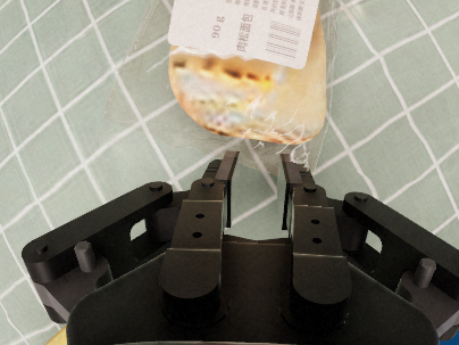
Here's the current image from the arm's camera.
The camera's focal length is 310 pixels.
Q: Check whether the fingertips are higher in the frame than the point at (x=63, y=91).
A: No.
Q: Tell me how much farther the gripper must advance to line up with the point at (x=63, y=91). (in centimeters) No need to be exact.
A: That'd be 3 cm.
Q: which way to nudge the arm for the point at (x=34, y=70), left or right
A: Left, no doubt.
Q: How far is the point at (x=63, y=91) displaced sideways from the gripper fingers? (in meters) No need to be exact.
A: About 0.13 m to the left, I think.
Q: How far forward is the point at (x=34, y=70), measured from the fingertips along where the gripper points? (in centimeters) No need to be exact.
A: Around 4 cm to go.
